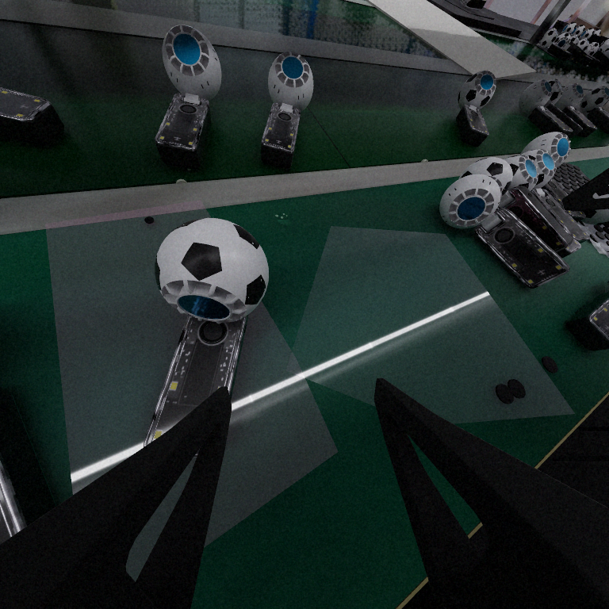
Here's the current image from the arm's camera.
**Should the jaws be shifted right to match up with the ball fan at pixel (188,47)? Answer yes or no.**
No

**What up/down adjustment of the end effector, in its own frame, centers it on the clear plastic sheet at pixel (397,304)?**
Down by 0.018 m

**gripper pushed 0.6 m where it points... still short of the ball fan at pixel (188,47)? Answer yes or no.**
No

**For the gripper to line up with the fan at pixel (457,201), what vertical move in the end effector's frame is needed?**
Up by 0.083 m

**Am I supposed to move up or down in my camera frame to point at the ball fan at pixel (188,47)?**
Up

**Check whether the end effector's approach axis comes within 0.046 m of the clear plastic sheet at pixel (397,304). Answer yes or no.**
No

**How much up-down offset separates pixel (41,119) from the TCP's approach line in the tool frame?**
Up by 0.157 m

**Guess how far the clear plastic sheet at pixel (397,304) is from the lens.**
~0.242 m

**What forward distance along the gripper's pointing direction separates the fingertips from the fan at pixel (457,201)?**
~0.229 m

